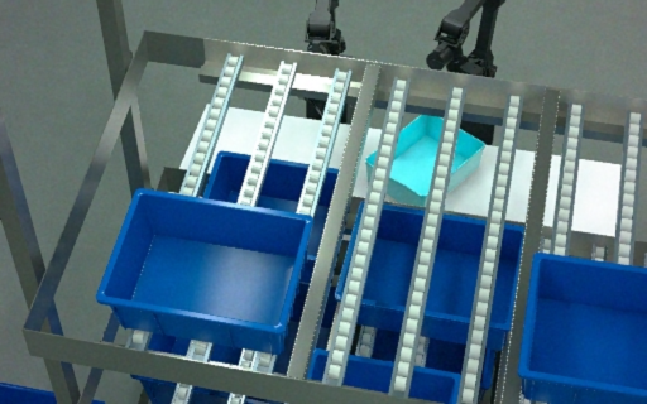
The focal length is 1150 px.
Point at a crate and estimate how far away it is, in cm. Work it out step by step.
Pixel: (183, 240)
Edges: (111, 254), (299, 287)
Span in pixels = √((299 - 111)² + (287 - 254)²) = 191 px
True span ≈ 40.6 cm
Distance = focal length × true span / span in pixels = 1150 × 40.6 / 191 = 244.5 cm
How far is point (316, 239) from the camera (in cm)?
317.6
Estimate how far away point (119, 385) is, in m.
3.772
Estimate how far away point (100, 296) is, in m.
2.360
